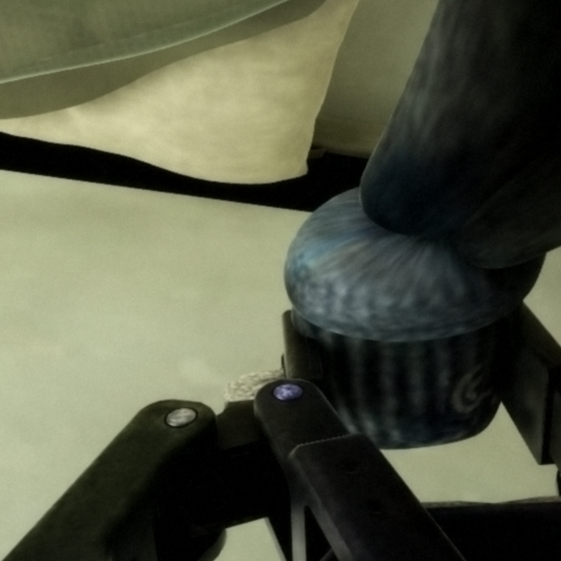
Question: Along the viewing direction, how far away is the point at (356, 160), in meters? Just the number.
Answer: 0.400

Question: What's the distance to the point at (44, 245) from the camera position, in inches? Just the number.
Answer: 12.6

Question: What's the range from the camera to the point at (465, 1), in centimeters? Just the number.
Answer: 10.8

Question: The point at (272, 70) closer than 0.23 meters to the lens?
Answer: no

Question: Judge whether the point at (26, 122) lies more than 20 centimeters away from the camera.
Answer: yes

